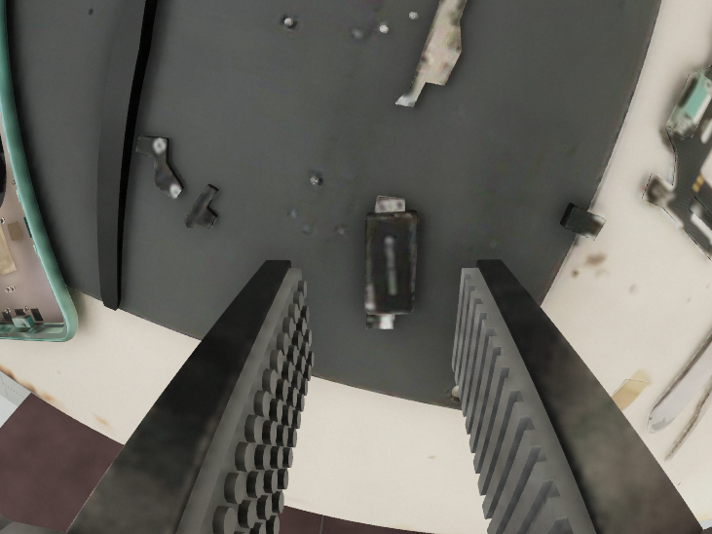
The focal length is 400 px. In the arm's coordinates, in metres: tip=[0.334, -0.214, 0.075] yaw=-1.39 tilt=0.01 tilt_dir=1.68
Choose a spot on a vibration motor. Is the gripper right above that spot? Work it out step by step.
Vibration motor: at (383, 297)
Going straight down, the gripper lands at: (384, 260)
Offset right in the picture ~ 0.000 m
Offset up in the picture ~ -0.011 m
Picture right, in the arm's axes = (cos(yaw), sin(yaw)) = (cos(-1.39), sin(-1.39)) = (0.180, -0.984)
Picture up, in the arm's axes = (-sin(yaw), cos(yaw)) = (0.984, 0.180)
Move = offset right * picture right + offset up * picture up = 0.000 * (0.180, -0.984) + (-0.011) * (0.984, 0.180) = (-0.011, -0.002) m
New position = tip + move = (0.334, -0.214) + (-0.011, -0.002) = (0.323, -0.216) m
Length of the move = sqrt((-0.011)**2 + (-0.002)**2) = 0.011 m
Lined up (within 0.02 m)? 0.011 < 0.02, so yes
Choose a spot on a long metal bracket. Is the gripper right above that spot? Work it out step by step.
Long metal bracket: at (444, 28)
Going straight down, the gripper lands at: (384, 260)
Offset right in the picture ~ 0.014 m
Offset up in the picture ~ 0.054 m
Picture right, in the arm's axes = (cos(yaw), sin(yaw)) = (cos(-1.39), sin(-1.39)) = (0.180, -0.984)
Picture up, in the arm's axes = (-sin(yaw), cos(yaw)) = (0.984, 0.180)
Move = offset right * picture right + offset up * picture up = 0.014 * (0.180, -0.984) + 0.054 * (0.984, 0.180) = (0.056, -0.004) m
New position = tip + move = (0.334, -0.214) + (0.056, -0.004) = (0.390, -0.218) m
Length of the move = sqrt(0.056**2 + (-0.004)**2) = 0.056 m
Lined up (within 0.02 m)? 0.056 >= 0.02, so no
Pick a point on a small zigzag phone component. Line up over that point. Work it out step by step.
Small zigzag phone component: at (153, 143)
Going straight down, the gripper lands at: (384, 260)
Offset right in the picture ~ -0.058 m
Offset up in the picture ~ 0.031 m
Picture right, in the arm's axes = (cos(yaw), sin(yaw)) = (cos(-1.39), sin(-1.39)) = (0.180, -0.984)
Picture up, in the arm's axes = (-sin(yaw), cos(yaw)) = (0.984, 0.180)
Move = offset right * picture right + offset up * picture up = -0.058 * (0.180, -0.984) + 0.031 * (0.984, 0.180) = (0.020, 0.063) m
New position = tip + move = (0.334, -0.214) + (0.020, 0.063) = (0.354, -0.151) m
Length of the move = sqrt(0.020**2 + 0.063**2) = 0.066 m
Already lined up (within 0.02 m)? 0.066 >= 0.02, so no
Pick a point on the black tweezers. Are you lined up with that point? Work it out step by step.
Black tweezers: at (122, 97)
Going straight down, the gripper lands at: (384, 260)
Offset right in the picture ~ -0.065 m
Offset up in the picture ~ 0.043 m
Picture right, in the arm's axes = (cos(yaw), sin(yaw)) = (cos(-1.39), sin(-1.39)) = (0.180, -0.984)
Picture up, in the arm's axes = (-sin(yaw), cos(yaw)) = (0.984, 0.180)
Move = offset right * picture right + offset up * picture up = -0.065 * (0.180, -0.984) + 0.043 * (0.984, 0.180) = (0.031, 0.072) m
New position = tip + move = (0.334, -0.214) + (0.031, 0.072) = (0.365, -0.142) m
Length of the move = sqrt(0.031**2 + 0.072**2) = 0.078 m
Lined up (within 0.02 m)? 0.078 >= 0.02, so no
